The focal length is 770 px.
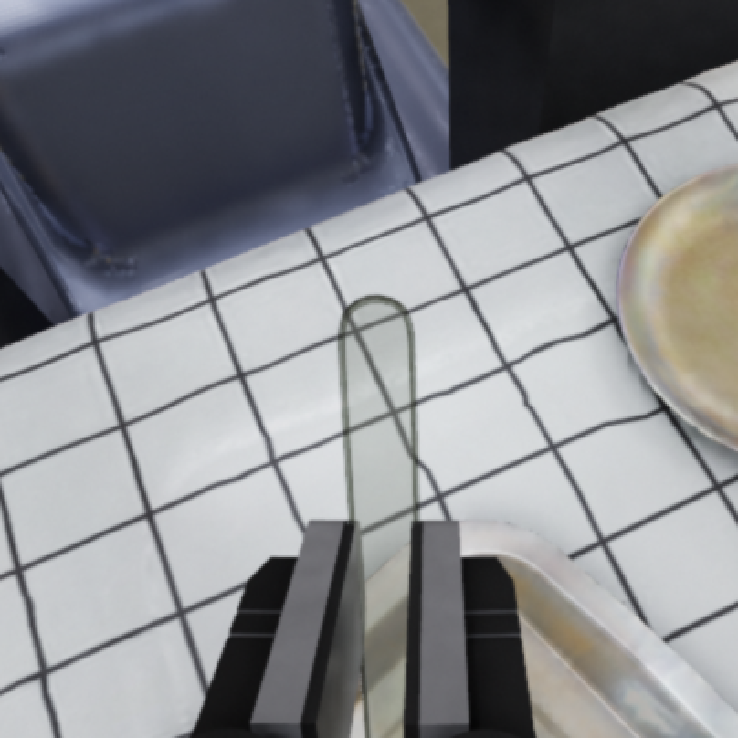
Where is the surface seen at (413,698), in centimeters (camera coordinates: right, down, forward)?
(0.5, 3.4, 7.6)

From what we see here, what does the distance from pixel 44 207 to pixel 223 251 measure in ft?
0.345

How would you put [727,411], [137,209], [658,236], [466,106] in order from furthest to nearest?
1. [466,106]
2. [137,209]
3. [658,236]
4. [727,411]

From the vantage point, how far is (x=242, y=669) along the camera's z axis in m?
0.087

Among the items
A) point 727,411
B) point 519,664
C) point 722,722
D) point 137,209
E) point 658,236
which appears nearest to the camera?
point 519,664

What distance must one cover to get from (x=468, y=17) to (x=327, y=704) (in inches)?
20.21

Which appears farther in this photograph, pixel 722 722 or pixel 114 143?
pixel 114 143

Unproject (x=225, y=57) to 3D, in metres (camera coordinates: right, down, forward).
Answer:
(-0.072, -0.159, 0.422)

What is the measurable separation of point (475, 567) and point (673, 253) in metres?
0.240

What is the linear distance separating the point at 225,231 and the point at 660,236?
0.987 ft

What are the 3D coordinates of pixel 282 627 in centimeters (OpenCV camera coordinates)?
(-1.0, 3.0, 8.7)

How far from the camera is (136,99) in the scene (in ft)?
1.382

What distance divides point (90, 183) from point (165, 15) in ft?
0.346

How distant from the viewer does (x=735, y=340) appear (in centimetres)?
28.1

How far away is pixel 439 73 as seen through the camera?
0.836 metres

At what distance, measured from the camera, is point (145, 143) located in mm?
445

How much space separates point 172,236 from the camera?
50.7 centimetres

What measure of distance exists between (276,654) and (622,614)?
17.0 centimetres

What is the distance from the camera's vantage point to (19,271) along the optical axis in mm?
786

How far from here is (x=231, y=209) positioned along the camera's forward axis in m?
0.509

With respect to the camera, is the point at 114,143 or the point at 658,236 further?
the point at 114,143

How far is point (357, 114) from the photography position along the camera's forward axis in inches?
19.39

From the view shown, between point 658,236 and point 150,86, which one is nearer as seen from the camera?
point 658,236
